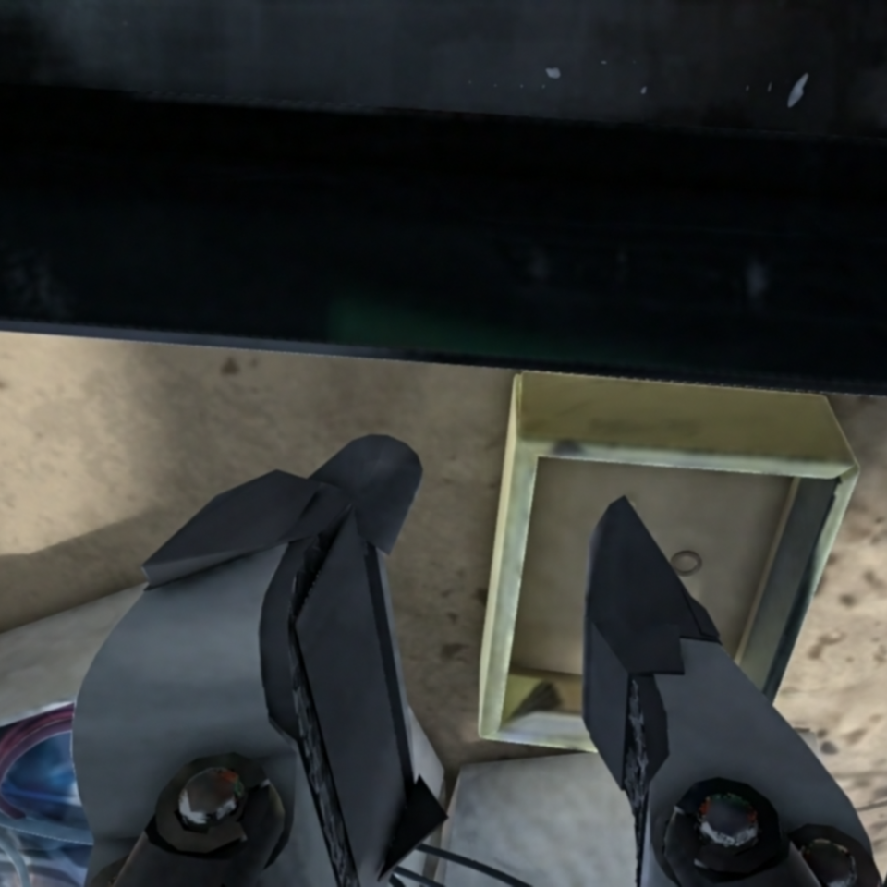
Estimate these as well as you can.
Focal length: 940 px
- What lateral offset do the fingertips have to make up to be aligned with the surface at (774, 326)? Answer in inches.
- Right: 2 in.
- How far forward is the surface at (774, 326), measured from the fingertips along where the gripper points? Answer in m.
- 0.04 m.
